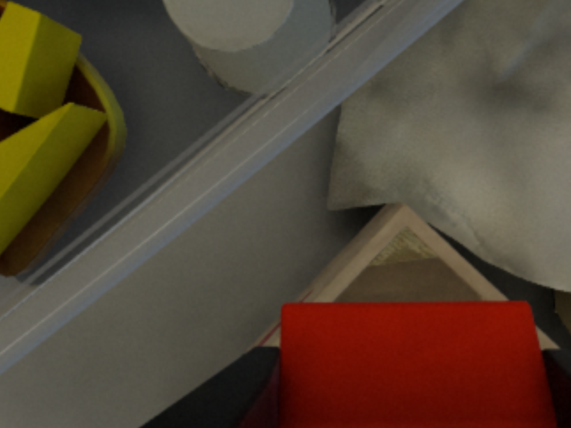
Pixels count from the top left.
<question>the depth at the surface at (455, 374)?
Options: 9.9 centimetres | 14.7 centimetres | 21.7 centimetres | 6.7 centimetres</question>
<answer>9.9 centimetres</answer>
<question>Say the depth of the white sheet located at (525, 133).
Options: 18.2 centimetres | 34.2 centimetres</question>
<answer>18.2 centimetres</answer>
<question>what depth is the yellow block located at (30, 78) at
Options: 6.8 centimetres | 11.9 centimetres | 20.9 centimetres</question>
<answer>20.9 centimetres</answer>
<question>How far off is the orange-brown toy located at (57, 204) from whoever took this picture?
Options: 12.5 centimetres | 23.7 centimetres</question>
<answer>23.7 centimetres</answer>
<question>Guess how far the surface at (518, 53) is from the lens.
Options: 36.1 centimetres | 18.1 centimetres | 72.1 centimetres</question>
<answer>18.1 centimetres</answer>
